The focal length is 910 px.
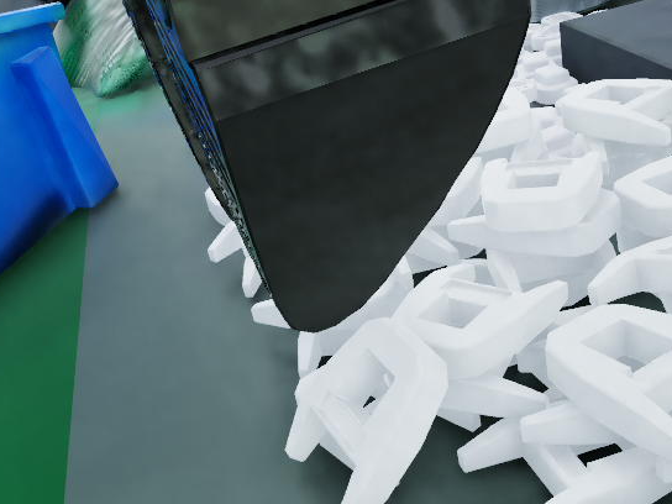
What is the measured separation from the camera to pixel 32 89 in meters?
0.271

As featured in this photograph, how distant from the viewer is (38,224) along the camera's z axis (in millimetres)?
275

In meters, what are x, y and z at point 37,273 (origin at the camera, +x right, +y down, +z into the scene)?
(-0.085, 0.006, 0.254)

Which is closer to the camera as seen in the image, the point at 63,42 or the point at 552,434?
the point at 552,434

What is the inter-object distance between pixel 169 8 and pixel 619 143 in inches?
6.47

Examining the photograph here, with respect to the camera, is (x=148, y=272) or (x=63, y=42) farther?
(x=63, y=42)

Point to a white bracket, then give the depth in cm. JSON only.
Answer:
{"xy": [336, 407], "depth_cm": 14.6}

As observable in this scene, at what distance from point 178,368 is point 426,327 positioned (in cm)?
6.7

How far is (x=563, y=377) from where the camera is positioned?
136 millimetres

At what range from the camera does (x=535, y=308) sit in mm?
152

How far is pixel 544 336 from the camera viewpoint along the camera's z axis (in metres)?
0.160

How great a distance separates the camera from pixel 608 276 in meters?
0.159

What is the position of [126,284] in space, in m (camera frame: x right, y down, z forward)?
(-0.055, 0.009, 0.236)

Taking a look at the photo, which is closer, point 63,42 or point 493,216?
point 493,216

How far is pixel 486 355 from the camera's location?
146 millimetres

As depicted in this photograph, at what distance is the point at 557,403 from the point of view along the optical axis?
0.149 meters

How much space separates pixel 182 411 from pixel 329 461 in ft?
0.121
